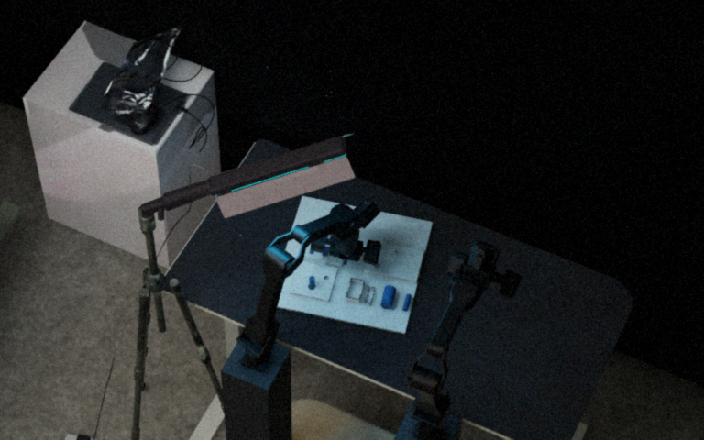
| measured distance point (487, 323) to the foil bag located at (150, 68) | 1.44 metres |
| farther from lens, the light stand located at (321, 171) or the computer mouse located at (149, 116) | the computer mouse |
| camera depth of the foil bag located at (150, 68) | 5.14 metres |
| estimated depth of point (487, 323) | 4.45 metres |
| depth at point (621, 437) | 5.24 metres |
| point (167, 91) → the light stand located at (321, 171) length | 1.42 metres |
